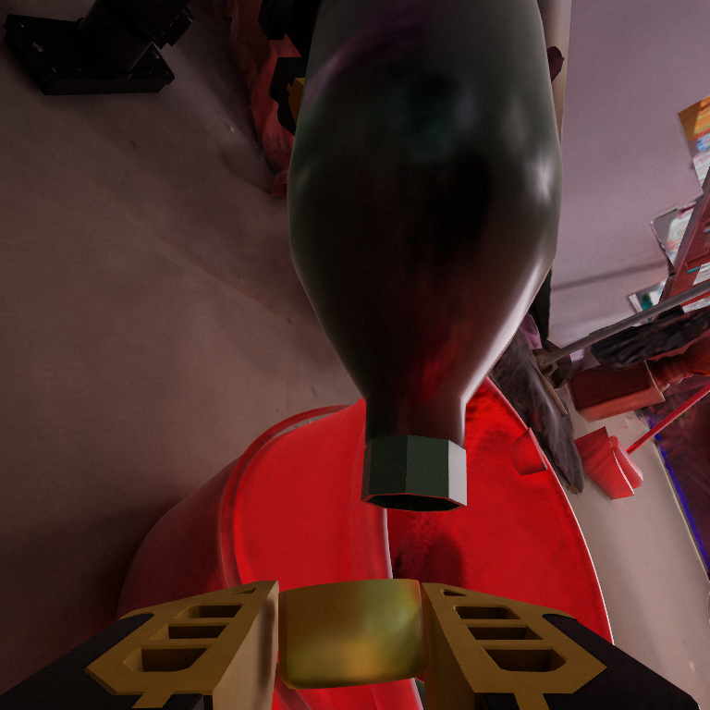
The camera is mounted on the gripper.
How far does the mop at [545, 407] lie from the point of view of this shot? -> about 133.4 cm
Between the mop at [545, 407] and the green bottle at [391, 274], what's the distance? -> about 132.5 cm
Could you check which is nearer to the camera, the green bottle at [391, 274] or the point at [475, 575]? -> the green bottle at [391, 274]
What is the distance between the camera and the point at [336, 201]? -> about 12.5 cm
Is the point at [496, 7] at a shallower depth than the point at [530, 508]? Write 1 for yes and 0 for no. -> 1
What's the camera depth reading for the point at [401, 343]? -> about 12.0 cm
